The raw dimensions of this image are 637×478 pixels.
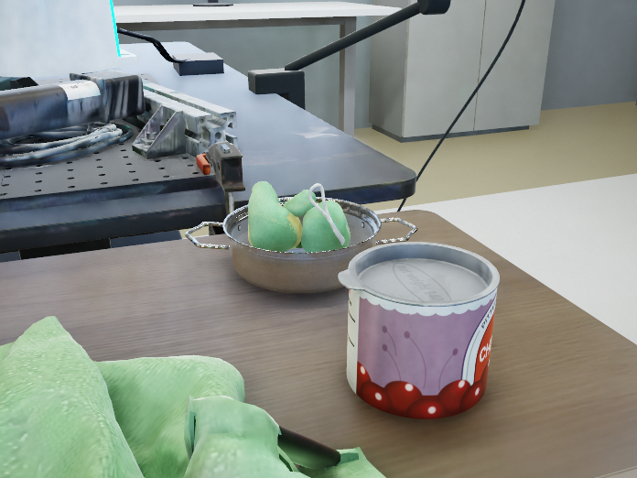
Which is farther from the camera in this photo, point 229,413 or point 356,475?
point 356,475

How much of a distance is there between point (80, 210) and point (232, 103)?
42.4 cm

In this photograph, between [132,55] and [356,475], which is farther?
[132,55]

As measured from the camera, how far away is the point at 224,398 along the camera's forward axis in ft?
0.66

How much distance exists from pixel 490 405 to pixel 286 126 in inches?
21.05

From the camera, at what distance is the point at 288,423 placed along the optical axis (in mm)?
275

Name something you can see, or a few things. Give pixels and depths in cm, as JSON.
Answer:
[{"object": "green yellow plush toy", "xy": [264, 228], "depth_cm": 39.7}, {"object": "purple container", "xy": [408, 363], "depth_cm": 26.8}]

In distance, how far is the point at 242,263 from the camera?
394 mm

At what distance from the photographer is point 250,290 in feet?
1.28

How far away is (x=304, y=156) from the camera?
0.65 meters

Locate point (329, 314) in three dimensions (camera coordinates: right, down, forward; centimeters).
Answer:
(0.6, 4.2, 36.3)

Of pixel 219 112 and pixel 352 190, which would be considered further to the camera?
pixel 219 112

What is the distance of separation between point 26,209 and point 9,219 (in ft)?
0.07

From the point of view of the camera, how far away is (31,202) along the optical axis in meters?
0.51

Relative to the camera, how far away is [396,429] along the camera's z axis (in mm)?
271

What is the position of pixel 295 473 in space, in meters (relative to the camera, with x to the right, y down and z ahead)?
(-0.007, 0.068, 0.188)

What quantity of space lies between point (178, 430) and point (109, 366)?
5.6cm

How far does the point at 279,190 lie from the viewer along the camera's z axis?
1.809 ft
